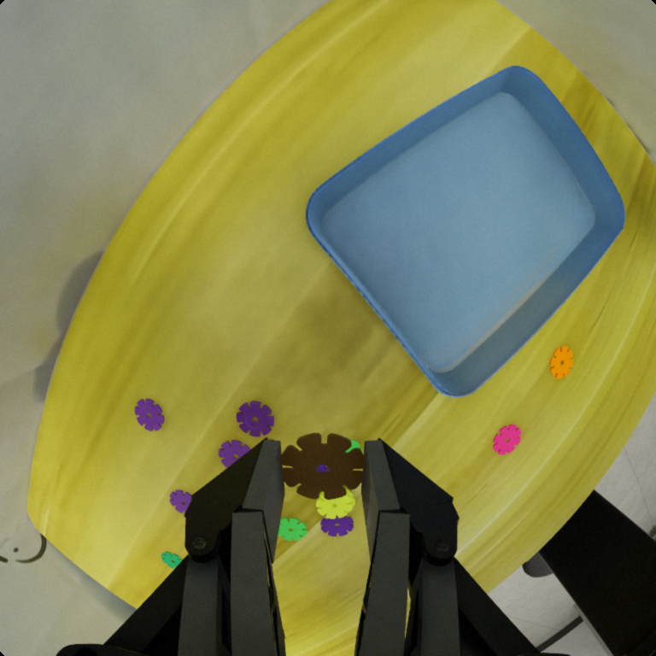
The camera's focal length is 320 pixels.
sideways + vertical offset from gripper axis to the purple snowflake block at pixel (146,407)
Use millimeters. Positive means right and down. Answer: -164, 49
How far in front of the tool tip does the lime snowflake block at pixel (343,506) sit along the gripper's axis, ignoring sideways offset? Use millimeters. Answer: 113
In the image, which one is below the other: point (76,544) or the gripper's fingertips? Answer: point (76,544)
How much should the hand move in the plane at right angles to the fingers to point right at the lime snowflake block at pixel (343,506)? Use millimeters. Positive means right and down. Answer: 16, 135
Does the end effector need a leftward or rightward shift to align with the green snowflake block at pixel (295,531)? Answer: left
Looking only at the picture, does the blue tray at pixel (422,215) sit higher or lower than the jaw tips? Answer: higher
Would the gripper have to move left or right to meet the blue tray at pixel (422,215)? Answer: right
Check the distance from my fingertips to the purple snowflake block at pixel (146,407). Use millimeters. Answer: 215
